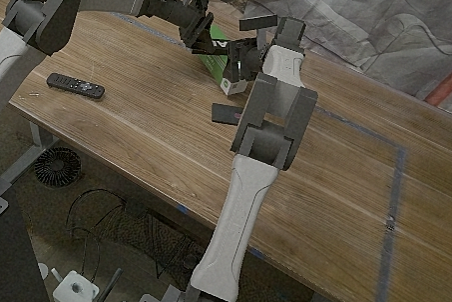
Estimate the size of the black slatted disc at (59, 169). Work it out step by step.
Actual size: about 21.6 cm
Edge pixels: (33, 169), (81, 169)
Apparent size = 81 - 33 = 48 px
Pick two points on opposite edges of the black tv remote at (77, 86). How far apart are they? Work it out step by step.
Actual size: about 14.3 cm
Edge pixels: (47, 78), (103, 93)
Apparent size = sqrt((103 - 47)^2 + (93 - 78)^2) = 58 px
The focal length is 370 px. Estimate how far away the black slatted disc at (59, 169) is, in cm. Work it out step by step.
Depth = focal length * actual size / apparent size = 370 * 21.6 / 48 = 166.5 cm
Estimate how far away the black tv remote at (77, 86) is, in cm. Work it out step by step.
Depth = focal length * actual size / apparent size = 370 * 14.3 / 58 = 91.2 cm
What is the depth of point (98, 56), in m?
1.01
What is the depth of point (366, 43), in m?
1.11
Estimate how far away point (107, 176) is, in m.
1.78
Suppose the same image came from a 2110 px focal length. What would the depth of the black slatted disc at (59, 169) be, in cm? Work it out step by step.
Depth = focal length * actual size / apparent size = 2110 * 21.6 / 48 = 949.5 cm
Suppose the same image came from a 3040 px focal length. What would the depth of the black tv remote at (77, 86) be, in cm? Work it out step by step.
Depth = focal length * actual size / apparent size = 3040 * 14.3 / 58 = 749.5 cm
